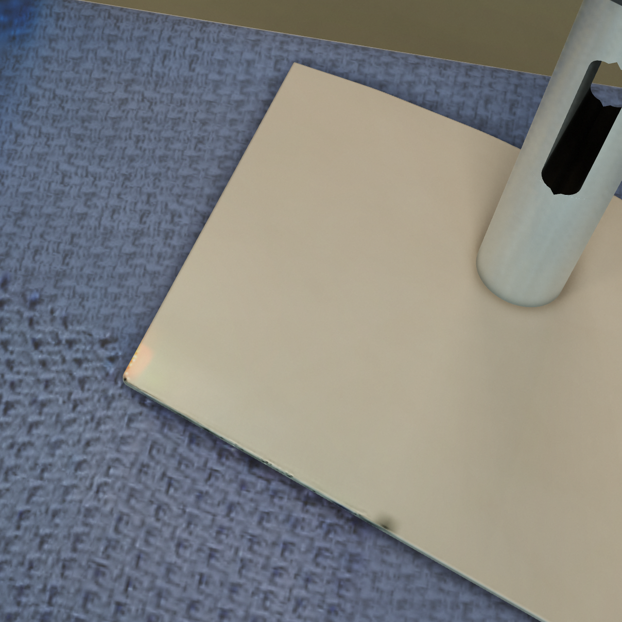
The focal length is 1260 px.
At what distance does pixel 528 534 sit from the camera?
430 mm

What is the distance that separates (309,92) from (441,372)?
0.427 ft

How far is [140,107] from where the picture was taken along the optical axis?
503mm

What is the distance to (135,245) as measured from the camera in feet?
1.55

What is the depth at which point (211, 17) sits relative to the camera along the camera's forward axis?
4.826 feet

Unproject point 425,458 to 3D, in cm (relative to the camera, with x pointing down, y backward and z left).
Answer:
(5.2, -43.9, -4.0)

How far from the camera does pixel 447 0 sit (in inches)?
59.83

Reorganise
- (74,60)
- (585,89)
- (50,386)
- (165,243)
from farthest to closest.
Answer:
(74,60), (165,243), (50,386), (585,89)

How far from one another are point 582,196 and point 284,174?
0.414 feet

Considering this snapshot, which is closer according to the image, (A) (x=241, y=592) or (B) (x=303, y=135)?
(A) (x=241, y=592)

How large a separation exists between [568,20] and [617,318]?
1128 millimetres

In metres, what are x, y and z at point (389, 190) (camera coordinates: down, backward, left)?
(-0.047, -0.488, -0.031)

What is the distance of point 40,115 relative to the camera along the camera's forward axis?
0.50 m

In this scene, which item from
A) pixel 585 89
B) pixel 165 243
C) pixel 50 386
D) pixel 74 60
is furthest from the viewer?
pixel 74 60

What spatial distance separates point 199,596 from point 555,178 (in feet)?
0.59

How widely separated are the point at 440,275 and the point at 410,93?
87 millimetres

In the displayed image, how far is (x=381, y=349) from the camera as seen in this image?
0.46 meters

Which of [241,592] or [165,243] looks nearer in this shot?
[241,592]

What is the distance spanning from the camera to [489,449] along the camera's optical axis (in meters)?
0.44

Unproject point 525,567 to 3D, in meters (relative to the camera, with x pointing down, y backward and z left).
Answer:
(0.086, -0.424, -0.072)

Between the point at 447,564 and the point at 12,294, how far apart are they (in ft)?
0.60

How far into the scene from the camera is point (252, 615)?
0.41 meters

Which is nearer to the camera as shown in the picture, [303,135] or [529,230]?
[529,230]
